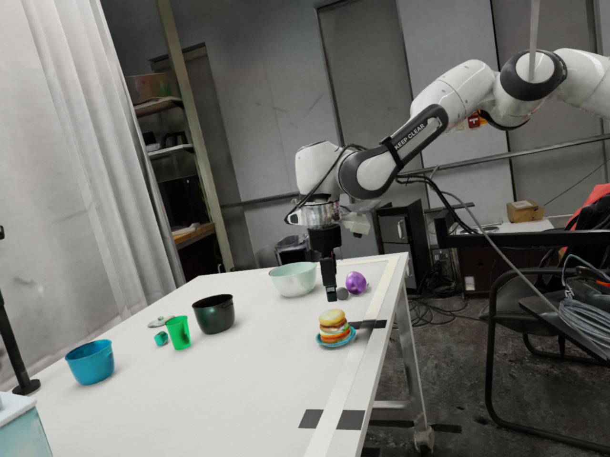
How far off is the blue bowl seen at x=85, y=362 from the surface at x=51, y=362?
About 442 mm

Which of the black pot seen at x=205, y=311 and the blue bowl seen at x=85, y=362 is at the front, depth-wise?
The blue bowl

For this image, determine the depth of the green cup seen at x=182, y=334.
About 1115 mm

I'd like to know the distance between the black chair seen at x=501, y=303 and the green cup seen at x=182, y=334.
About 1334 mm

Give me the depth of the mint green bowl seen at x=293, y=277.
About 1318 mm

